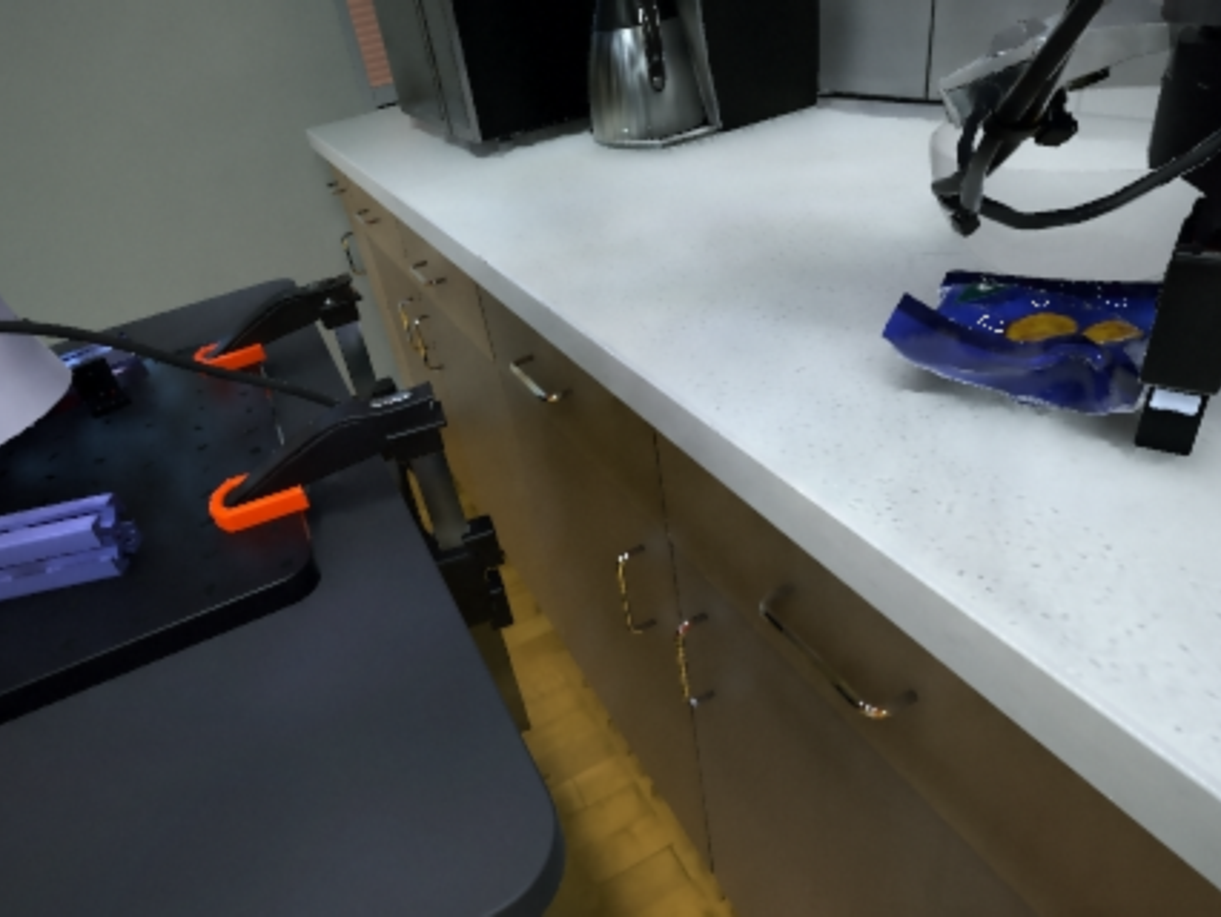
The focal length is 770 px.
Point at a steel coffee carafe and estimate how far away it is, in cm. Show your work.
Position in the image: (649, 55)
Edges: (588, 73), (693, 64)
Apparent size = sqrt((693 - 588)^2 + (73 - 64)^2) = 105 px
Real size: about 13.6 cm
Depth = focal length * real size / apparent size = 770 * 13.6 / 105 = 99.7 cm
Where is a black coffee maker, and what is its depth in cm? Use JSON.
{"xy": [738, 61], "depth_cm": 97.3}
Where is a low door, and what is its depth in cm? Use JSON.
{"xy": [574, 511], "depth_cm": 92.9}
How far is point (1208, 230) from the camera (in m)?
0.303
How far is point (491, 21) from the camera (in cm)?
106.8
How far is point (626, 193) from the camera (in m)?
0.866
